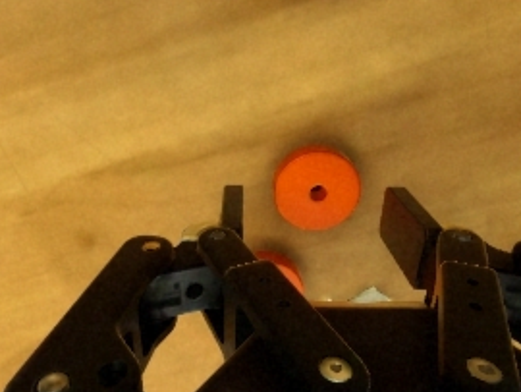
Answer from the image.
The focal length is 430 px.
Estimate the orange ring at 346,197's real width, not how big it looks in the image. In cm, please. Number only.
3.7
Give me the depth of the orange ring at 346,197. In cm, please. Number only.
18.3
